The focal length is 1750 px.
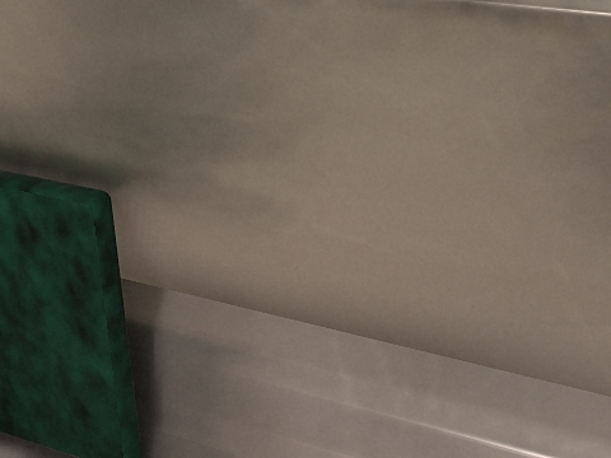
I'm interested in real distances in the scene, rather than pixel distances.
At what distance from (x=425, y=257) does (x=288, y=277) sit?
39mm

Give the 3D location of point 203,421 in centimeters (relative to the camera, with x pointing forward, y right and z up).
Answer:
(32.6, -1.9, -3.6)

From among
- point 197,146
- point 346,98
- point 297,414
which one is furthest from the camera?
point 297,414

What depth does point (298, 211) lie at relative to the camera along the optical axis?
27.9cm

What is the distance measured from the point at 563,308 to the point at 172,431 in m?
0.095

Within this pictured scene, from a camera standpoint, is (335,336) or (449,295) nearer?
(449,295)

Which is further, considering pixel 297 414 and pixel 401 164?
pixel 297 414

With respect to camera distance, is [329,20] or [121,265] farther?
[121,265]

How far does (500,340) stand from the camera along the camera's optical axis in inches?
11.17

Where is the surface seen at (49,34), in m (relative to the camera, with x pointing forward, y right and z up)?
(0.267, -0.039, 0.030)

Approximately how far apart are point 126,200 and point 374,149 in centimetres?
7.2

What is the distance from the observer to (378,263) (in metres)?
0.281

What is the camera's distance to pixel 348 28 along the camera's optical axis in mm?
225

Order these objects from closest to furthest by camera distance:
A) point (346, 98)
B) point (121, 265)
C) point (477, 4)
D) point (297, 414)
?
point (477, 4) < point (346, 98) < point (297, 414) < point (121, 265)

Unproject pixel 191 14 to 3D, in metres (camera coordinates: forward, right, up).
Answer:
(0.241, -0.016, 0.030)

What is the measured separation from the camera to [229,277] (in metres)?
0.316

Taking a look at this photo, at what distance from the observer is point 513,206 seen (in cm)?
24.4

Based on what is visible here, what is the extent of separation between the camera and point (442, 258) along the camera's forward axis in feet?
0.881

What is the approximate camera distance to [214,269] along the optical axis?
31.6 cm

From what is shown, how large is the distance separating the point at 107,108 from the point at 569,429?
3.55 inches

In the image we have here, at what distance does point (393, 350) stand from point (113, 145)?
0.061 meters

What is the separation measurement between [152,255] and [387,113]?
97 mm

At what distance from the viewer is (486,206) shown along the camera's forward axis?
248 millimetres
